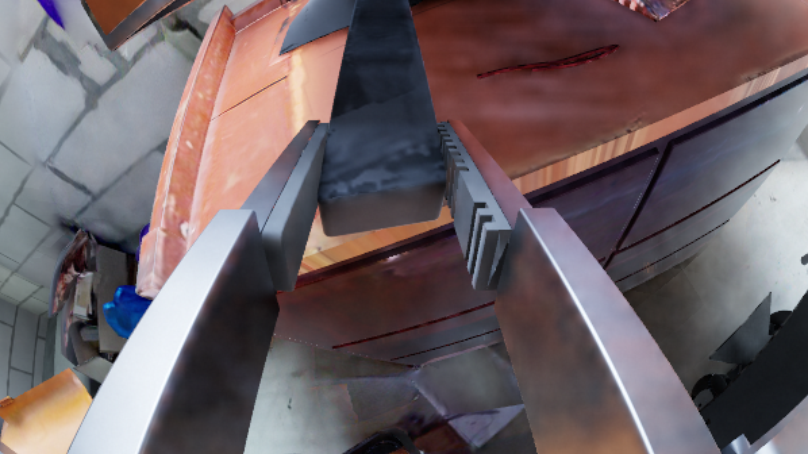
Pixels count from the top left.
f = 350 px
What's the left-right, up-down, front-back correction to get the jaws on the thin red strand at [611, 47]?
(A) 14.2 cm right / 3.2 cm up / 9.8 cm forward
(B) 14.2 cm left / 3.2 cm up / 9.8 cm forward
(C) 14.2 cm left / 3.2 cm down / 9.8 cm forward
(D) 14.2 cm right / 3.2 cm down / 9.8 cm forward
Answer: (A)
